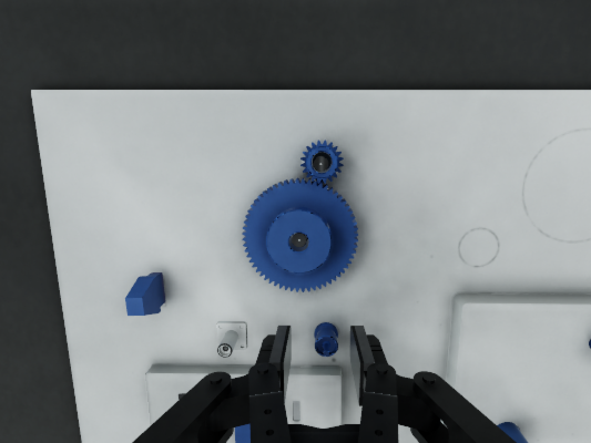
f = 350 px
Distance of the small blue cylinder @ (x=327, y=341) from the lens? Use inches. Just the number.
7.6
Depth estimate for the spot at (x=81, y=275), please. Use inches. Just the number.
8.3
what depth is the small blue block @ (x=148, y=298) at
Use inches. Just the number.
7.3
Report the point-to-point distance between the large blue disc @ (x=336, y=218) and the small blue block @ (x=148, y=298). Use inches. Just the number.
4.2
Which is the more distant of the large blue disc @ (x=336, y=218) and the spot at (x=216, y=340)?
spot at (x=216, y=340)
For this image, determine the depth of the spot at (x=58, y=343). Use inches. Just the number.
8.9
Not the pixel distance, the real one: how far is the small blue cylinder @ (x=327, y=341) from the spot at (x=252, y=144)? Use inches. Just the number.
4.6
